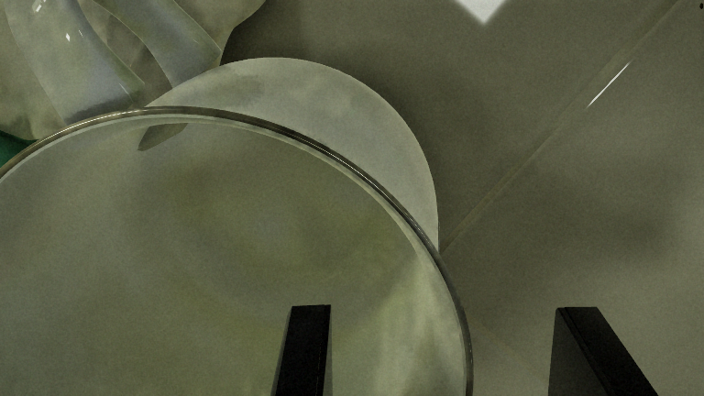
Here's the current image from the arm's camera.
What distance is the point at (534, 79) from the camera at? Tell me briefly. Maybe 206 mm.
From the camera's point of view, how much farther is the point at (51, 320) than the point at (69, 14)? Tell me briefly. 39 mm behind.
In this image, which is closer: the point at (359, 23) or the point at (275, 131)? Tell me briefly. The point at (275, 131) is nearer the lens.
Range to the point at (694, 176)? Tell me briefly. That's 211 mm.
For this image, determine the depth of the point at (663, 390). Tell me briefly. It's roughly 233 mm from the lens.
